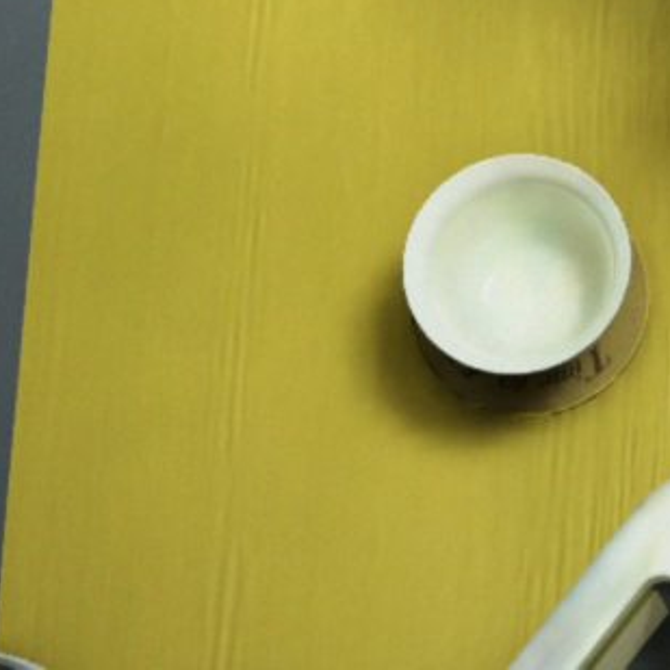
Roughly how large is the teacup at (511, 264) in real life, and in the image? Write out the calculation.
Physical size ≈ 9.0 cm
Edges: (401, 264), (630, 264)
Apparent size = 630 − 401 = 229 px
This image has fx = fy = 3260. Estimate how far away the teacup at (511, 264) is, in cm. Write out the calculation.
Depth = focal length × physical size / apparent size = 3260 × 9.0 / 229 = 128.1 cm
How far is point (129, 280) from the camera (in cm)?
134.5
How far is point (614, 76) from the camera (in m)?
1.356
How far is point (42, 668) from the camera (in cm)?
126.8
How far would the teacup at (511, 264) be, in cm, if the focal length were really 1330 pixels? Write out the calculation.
Depth = focal length × physical size / apparent size = 1330 × 9.0 / 229 = 52.3 cm
